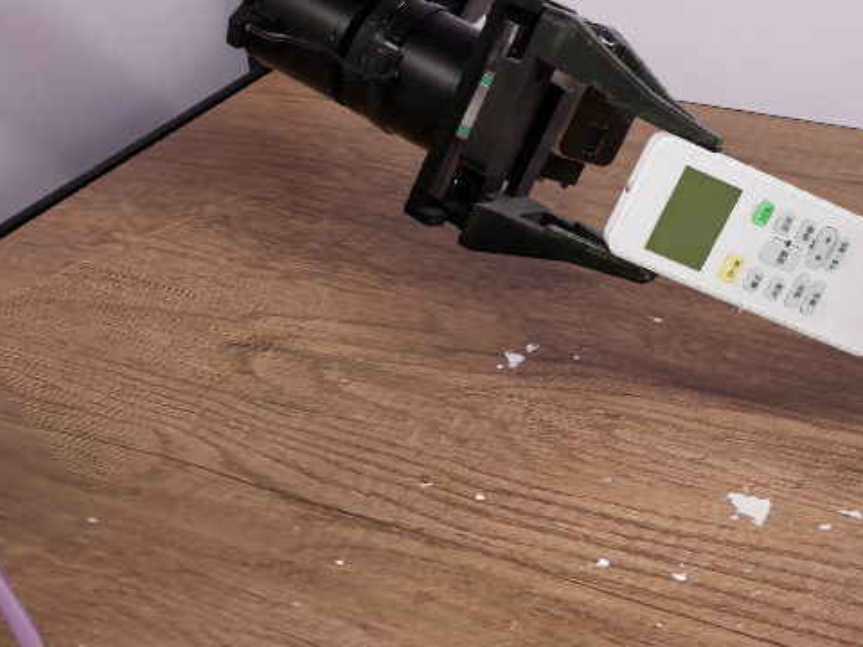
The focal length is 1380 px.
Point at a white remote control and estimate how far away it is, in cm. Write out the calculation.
Position in the image: (721, 223)
Opposite edges: (739, 306), (790, 185)
Size in the image = √((790 − 739)² + (306 − 185)²) = 131 px
Actual size ≈ 5.4 cm
Depth = focal length × actual size ÷ size in the image = 1380 × 5.4 ÷ 131 = 56.9 cm
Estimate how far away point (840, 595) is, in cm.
56.7
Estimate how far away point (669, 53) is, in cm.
105.4
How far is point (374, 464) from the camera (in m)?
0.643
